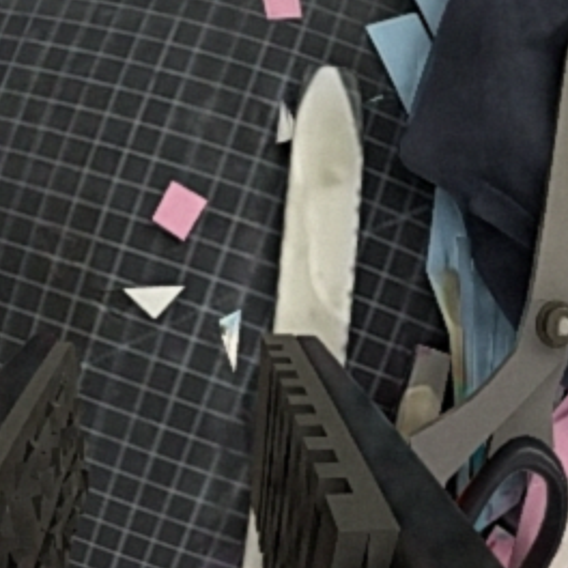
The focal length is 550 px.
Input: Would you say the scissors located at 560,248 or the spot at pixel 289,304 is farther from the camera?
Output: It's the spot at pixel 289,304.
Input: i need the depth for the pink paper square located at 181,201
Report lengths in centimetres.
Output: I'd estimate 16.7 centimeters.
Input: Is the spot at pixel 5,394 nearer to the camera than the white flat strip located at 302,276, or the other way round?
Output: The spot at pixel 5,394, I think.
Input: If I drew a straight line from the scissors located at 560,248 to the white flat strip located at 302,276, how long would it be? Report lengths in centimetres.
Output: About 7.6 centimeters apart.
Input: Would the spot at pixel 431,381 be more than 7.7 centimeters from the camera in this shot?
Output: Yes.
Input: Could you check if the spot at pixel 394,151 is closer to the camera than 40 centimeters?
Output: Yes.
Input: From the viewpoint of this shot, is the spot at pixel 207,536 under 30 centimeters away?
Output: Yes.
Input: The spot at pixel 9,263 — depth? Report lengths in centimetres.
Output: Close to 16.4 centimeters.
